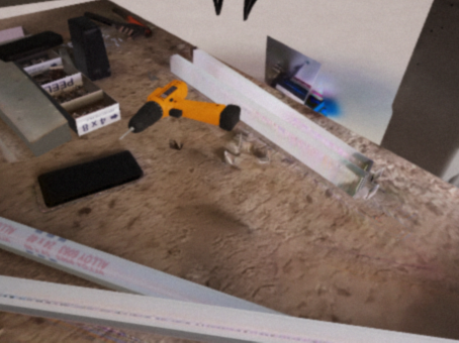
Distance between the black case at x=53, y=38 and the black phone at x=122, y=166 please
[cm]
51.2 cm
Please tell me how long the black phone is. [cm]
16.6 cm
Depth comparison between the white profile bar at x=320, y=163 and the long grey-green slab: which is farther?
the long grey-green slab
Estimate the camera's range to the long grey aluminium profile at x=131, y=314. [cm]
37.7 cm
